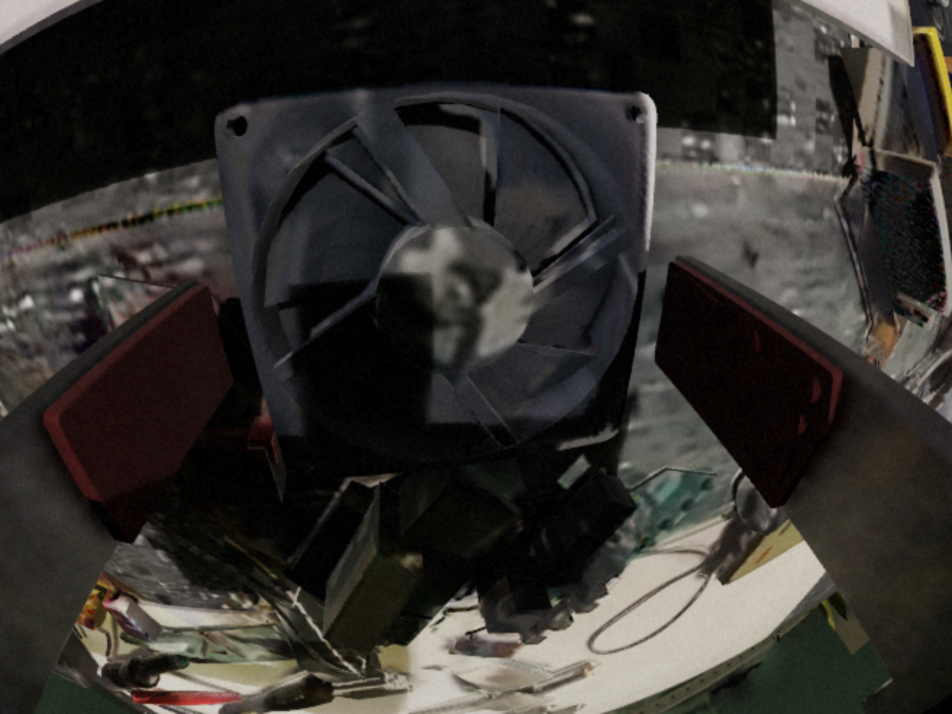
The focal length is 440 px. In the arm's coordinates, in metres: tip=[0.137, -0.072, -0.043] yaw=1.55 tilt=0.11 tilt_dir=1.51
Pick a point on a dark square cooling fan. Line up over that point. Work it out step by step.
Dark square cooling fan: at (449, 296)
Where the gripper would land: (434, 312)
Error right in the image ≈ 0.003 m
Error up in the image ≈ 0.003 m
Image right, in the arm's axes = (cos(yaw), sin(yaw)) = (cos(1.55), sin(1.55)) = (0.021, 1.000)
Image up, in the arm's axes = (-sin(yaw), cos(yaw)) = (-1.000, 0.021)
Move = error right × image right + error up × image up = 0.003 × (0.021, 1.000) + 0.003 × (-1.000, 0.021) = (-0.003, 0.003) m
Goal = tip + move = (0.137, -0.072) + (-0.003, 0.003) = (0.134, -0.069) m
Length of the move = √((-0.003)² + 0.003²) = 0.004 m
Lined up already (within 0.02 m)? 0.004 < 0.02, so yes
